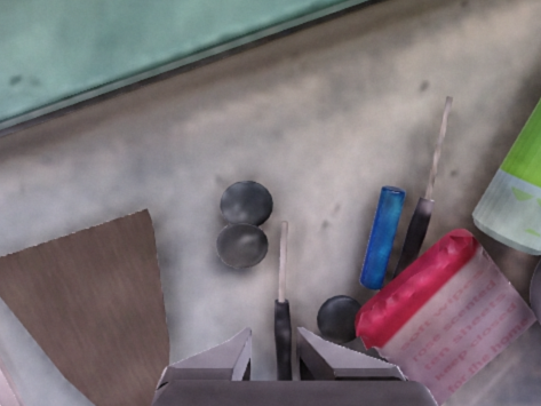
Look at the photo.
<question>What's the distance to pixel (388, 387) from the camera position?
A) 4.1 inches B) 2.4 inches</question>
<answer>A) 4.1 inches</answer>
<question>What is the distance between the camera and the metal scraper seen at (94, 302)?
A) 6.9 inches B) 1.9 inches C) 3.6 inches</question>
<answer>A) 6.9 inches</answer>
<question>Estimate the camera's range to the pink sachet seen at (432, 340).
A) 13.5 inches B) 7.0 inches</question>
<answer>B) 7.0 inches</answer>
